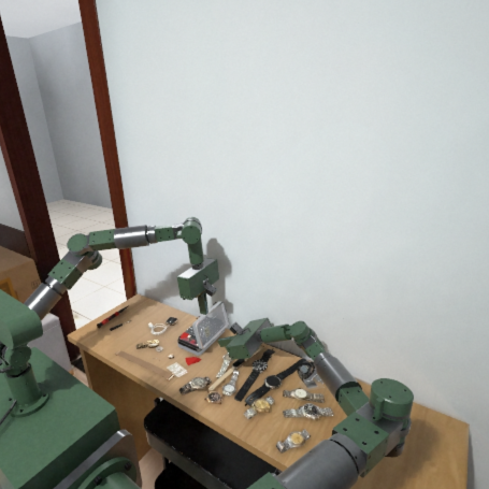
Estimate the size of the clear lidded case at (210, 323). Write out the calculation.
Physical size ~ 19.0 cm
Edges: (184, 350), (225, 309)
Apparent size = sqrt((225 - 184)**2 + (350 - 309)**2) = 58 px
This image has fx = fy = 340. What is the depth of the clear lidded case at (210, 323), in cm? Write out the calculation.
Depth = focal length * physical size / apparent size = 340 * 19.0 / 58 = 111.4 cm
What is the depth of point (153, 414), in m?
1.028
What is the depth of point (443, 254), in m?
0.720
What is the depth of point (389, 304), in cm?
82.8
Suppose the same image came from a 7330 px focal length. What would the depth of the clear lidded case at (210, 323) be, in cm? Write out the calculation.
Depth = focal length * physical size / apparent size = 7330 * 19.0 / 58 = 2401.2 cm
